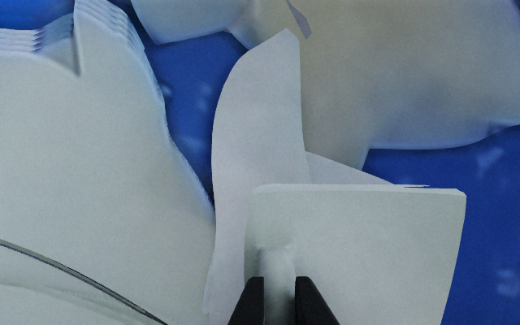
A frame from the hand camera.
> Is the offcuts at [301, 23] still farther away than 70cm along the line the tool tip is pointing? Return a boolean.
False
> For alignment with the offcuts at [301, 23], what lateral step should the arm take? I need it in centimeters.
right by 2.4
